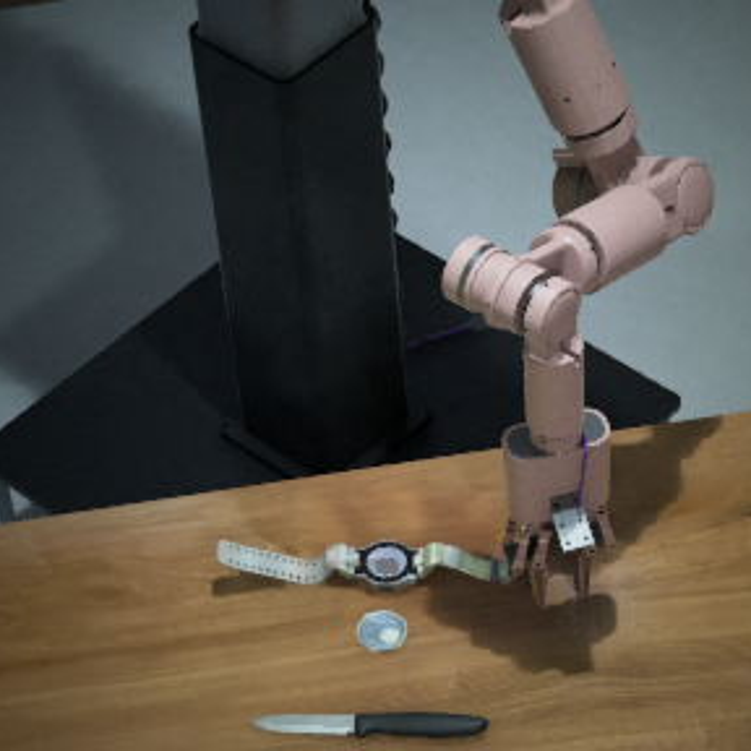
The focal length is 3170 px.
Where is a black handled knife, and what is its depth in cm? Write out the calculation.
Location: (431, 726)
Opposite edges: (258, 724), (487, 724)
Apparent size = 487 - 258 = 229 px
Real size ≈ 19.5 cm
Distance from the camera = focal length * real size / apparent size = 3170 * 19.5 / 229 = 269.9 cm
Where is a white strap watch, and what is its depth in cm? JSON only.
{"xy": [392, 569], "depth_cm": 279.1}
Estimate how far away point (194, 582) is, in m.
2.816
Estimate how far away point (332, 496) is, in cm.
287.9
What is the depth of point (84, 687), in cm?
274.0
